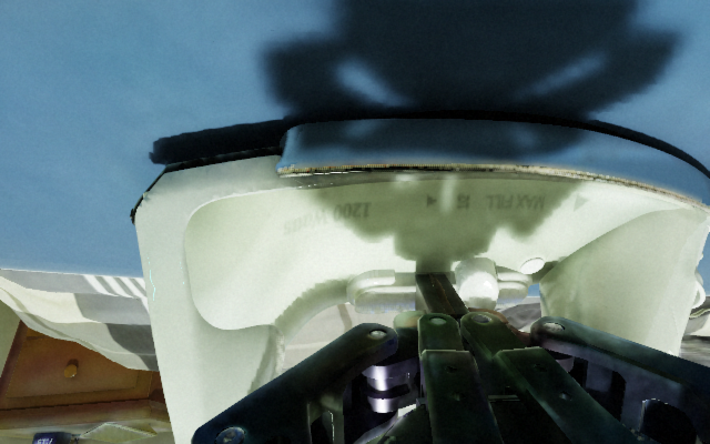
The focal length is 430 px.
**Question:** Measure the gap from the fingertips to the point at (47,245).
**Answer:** about 8.1 inches

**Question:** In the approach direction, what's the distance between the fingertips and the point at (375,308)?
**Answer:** about 0.3 inches

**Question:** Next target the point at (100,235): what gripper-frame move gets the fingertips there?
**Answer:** 6.4 inches left / 0.3 inches up / 2.6 inches forward

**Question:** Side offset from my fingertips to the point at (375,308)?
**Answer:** 0.8 inches left

